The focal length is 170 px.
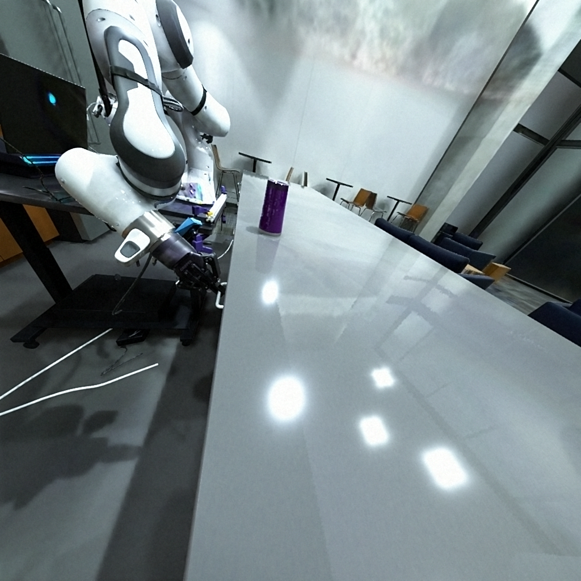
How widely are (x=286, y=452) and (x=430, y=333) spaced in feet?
1.228

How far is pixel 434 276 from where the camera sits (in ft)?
2.241

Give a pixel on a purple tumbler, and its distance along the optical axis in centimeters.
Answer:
(270, 216), 56.1 centimeters

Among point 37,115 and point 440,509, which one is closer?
point 440,509

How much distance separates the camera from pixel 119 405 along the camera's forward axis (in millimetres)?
850

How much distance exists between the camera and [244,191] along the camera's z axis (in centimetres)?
111.9

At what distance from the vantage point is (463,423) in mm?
229

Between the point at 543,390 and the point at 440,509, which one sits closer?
the point at 440,509

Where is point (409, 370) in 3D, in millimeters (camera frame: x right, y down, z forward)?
(189, 128, 277)

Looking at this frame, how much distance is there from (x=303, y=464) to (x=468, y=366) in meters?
0.350

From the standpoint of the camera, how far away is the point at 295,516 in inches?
5.32

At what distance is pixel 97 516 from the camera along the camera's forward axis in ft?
1.998

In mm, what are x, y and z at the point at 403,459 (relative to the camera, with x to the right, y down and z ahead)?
(118, 176, 182)

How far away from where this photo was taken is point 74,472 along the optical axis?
66.7 cm

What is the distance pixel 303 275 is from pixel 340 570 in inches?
15.46

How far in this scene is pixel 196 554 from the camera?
113mm

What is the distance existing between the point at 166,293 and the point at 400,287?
4.553 ft
